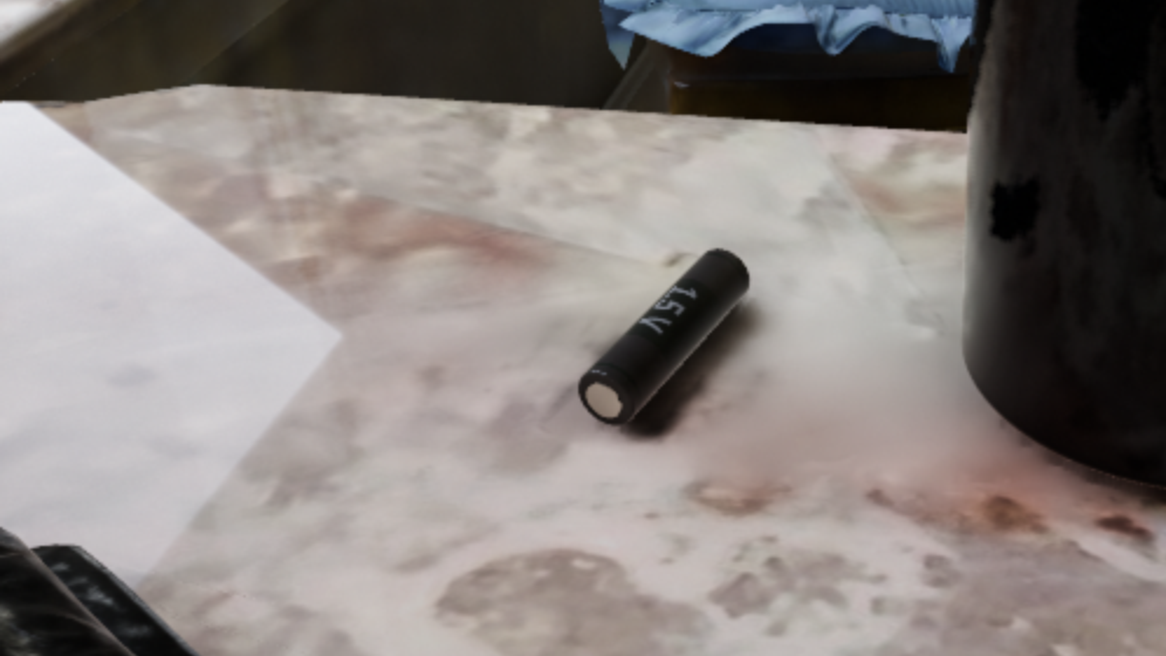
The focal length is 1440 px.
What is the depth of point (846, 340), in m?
0.295
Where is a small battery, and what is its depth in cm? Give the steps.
Pixel: (628, 361)
Endpoints: (641, 314), (688, 357)
Apparent span = sqrt((688 - 641)^2 + (357 - 314)^2) = 64 px
Real span: about 1.2 cm
Depth = focal length * real span / apparent span = 1440 * 1.2 / 64 = 27.0 cm
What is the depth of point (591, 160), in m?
0.368
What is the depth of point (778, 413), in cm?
27.6
